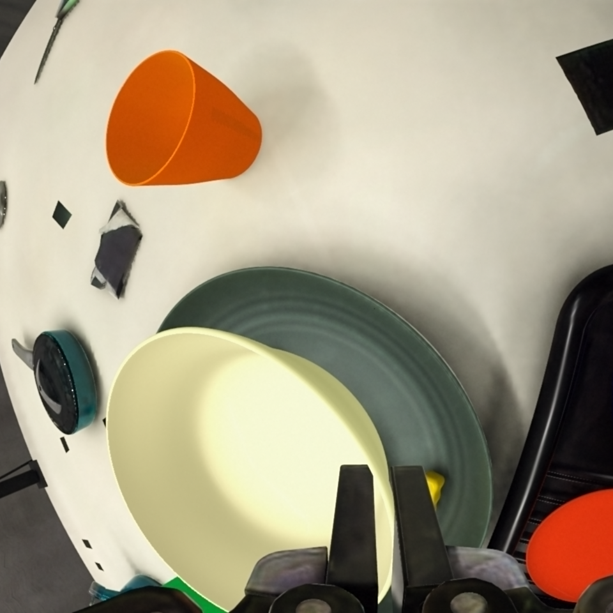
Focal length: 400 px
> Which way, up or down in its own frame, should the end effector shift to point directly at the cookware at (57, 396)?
down
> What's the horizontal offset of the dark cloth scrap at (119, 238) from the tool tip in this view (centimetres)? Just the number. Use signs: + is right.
-21.4
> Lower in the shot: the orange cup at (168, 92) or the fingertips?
the fingertips
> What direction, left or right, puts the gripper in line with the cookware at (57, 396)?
left
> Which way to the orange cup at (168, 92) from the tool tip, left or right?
left
